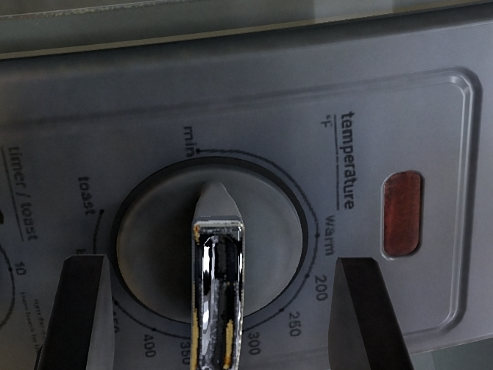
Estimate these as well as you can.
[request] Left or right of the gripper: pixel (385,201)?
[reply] right
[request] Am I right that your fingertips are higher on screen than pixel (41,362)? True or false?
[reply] True
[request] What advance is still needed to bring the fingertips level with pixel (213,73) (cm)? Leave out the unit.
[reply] 1.8
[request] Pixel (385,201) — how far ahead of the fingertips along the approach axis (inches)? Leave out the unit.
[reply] 0.8
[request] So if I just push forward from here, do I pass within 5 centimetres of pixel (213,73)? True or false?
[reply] True
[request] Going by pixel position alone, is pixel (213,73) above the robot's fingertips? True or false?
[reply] True
